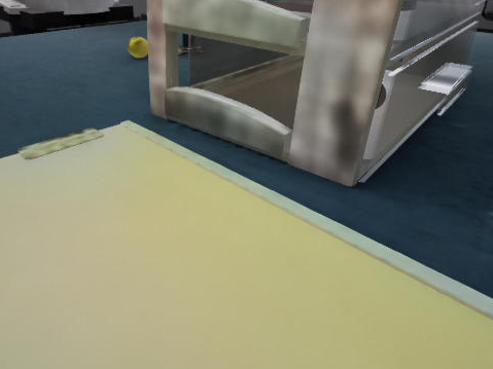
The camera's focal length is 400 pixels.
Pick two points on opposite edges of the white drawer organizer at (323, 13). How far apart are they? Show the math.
Physical size ≈ 22.5 cm
Edge pixels: (147, 32), (475, 32)
Size in the image = 475 - 147 = 328 px
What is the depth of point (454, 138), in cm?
25.2
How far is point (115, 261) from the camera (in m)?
0.139
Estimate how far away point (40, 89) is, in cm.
32.5
